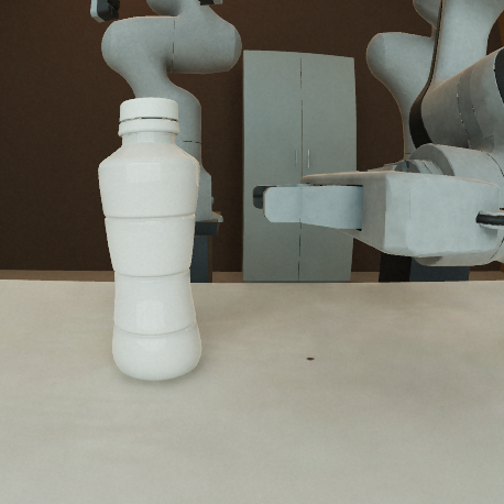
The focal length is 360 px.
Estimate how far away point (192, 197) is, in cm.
21.9
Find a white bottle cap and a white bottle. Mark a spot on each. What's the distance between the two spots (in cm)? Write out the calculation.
White bottle cap: at (143, 109), depth ≈ 20.0 cm
White bottle: at (145, 248), depth ≈ 20.9 cm
Gap in the image plane ≈ 8.4 cm
Depth gap = 20.9 - 20.0 = 0.9 cm
Distance = sqrt(gap in the image plane^2 + depth gap^2) = sqrt(8.4^2 + 0.9^2) = 8.4 cm
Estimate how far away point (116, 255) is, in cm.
21.8
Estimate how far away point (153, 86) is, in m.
0.536
